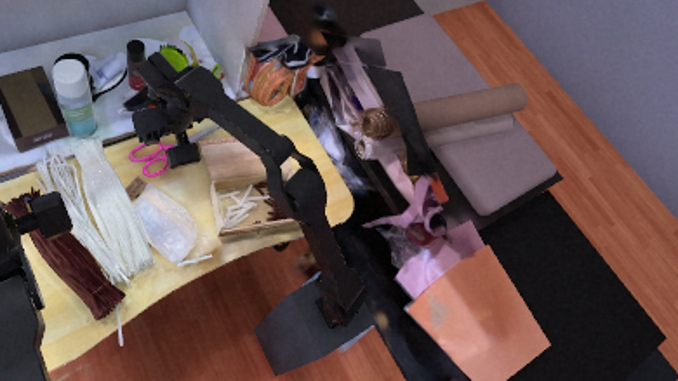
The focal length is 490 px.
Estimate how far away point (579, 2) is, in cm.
210.7
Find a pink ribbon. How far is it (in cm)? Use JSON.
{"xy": [425, 188], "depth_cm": 105.8}
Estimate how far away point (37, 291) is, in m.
0.54
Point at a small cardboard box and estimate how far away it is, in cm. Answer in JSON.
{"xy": [228, 171], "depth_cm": 111.2}
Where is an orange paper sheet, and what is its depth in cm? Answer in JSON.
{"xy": [498, 348], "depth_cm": 109.5}
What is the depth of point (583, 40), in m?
2.15
